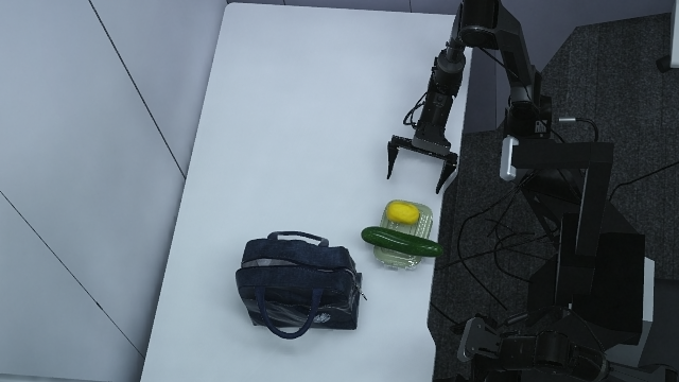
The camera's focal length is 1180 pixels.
Relative to the camera, the dark blue bag seen at (328, 275) sits at a depth of 2.32 meters.
Seen from the camera, the yellow fruit seen at (407, 215) lies at a depth of 2.44 meters.
The depth of the green cucumber seen at (383, 241) is 2.42 meters.
The camera's distance to the spot at (261, 378) comes out to 2.43 meters.
